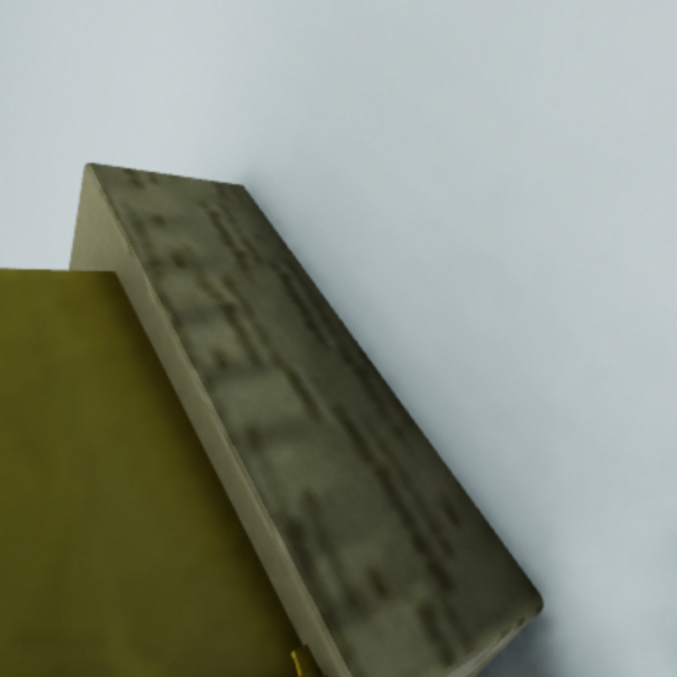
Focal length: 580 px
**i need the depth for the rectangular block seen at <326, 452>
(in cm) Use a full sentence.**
From the lens, the rectangular block seen at <326, 452> is about 18.1 cm away.

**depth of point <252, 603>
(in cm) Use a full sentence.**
The estimated depth of point <252, 603> from the camera is 14.9 cm.

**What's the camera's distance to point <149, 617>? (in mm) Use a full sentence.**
The camera sees point <149, 617> at a depth of 138 mm.

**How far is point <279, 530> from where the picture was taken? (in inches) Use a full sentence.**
Along the camera's viewing axis, point <279, 530> is 6.1 in out.

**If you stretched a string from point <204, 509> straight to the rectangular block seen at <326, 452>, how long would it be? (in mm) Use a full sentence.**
The straight-line distance between point <204, 509> and the rectangular block seen at <326, 452> is 39 mm.

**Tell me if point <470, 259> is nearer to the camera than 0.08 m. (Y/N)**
N.

